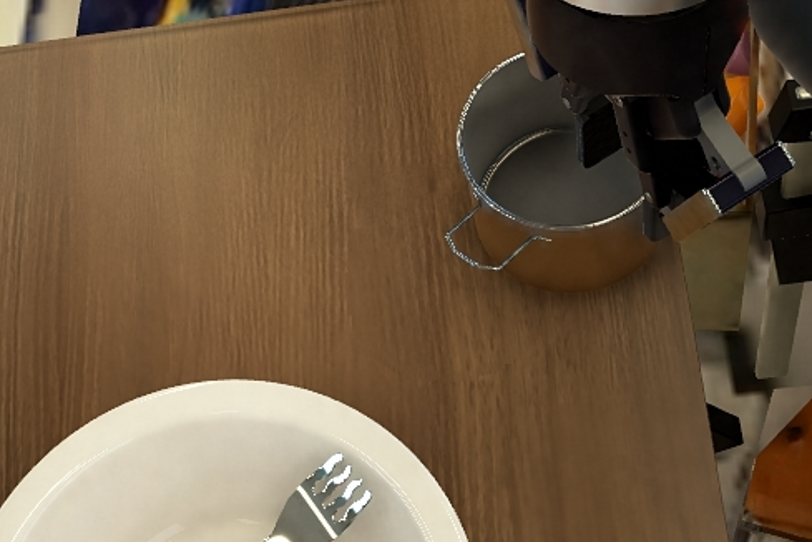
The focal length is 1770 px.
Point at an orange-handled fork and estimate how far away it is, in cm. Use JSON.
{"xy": [308, 517], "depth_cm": 71.2}
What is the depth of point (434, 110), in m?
0.846
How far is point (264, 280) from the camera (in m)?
0.818
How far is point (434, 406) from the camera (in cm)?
77.5
